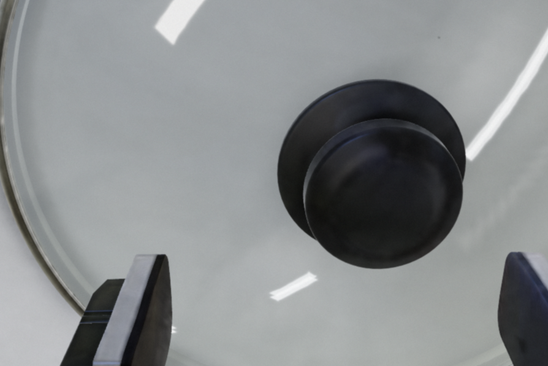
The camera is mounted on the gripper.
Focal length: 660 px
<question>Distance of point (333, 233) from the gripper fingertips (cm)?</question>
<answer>around 3.3 cm</answer>
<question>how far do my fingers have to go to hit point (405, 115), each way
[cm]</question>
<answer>right 2.5 cm, then up 1.8 cm, then forward 5.3 cm</answer>
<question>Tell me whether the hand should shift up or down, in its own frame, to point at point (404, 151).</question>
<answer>up</answer>
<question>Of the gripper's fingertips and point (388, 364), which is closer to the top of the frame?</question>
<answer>the gripper's fingertips</answer>
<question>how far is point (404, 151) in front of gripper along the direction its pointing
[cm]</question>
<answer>around 3.3 cm</answer>
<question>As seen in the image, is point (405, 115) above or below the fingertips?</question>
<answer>above</answer>
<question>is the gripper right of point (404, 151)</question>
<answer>no</answer>
